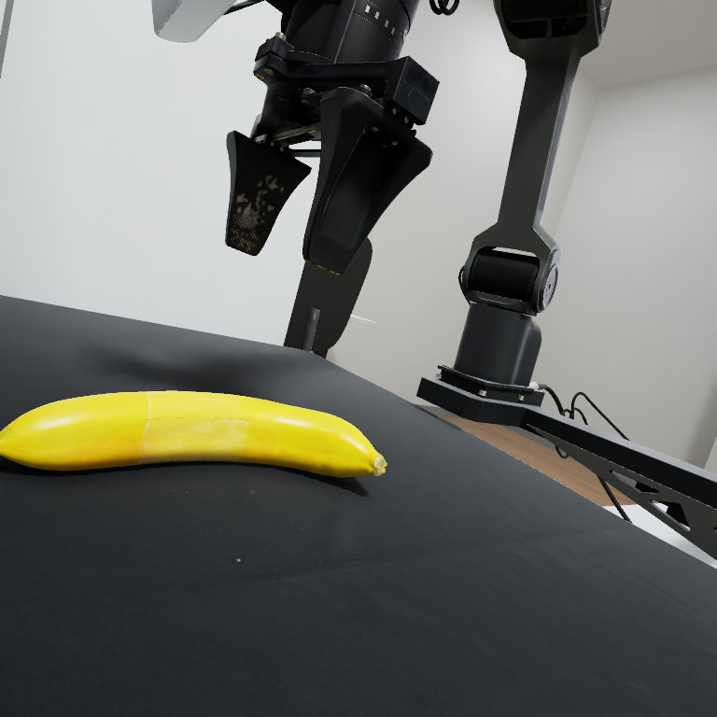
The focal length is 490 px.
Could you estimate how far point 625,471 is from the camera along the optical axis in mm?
470

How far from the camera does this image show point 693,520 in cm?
42.2

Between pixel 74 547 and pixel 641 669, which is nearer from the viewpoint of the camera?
pixel 74 547

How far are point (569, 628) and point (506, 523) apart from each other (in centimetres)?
9.9

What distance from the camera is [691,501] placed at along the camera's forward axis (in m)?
0.425

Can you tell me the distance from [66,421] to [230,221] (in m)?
0.159

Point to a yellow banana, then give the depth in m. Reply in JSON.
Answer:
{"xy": [266, 437], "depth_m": 0.278}

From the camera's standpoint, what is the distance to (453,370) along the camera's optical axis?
1.916ft

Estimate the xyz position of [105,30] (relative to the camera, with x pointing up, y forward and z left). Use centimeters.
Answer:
(37.5, 56.4, 28.9)

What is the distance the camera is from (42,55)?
539 millimetres

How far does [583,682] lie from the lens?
176mm

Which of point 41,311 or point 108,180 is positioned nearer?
point 41,311

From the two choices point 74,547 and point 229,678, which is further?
point 74,547

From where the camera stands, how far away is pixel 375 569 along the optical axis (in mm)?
212

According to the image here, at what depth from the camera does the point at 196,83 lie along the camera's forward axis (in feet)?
2.067

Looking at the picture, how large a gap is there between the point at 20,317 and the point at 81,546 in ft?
1.321

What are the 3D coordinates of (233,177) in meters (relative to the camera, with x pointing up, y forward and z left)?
(0.115, 0.313, 0.079)

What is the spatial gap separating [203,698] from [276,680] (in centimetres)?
2.1
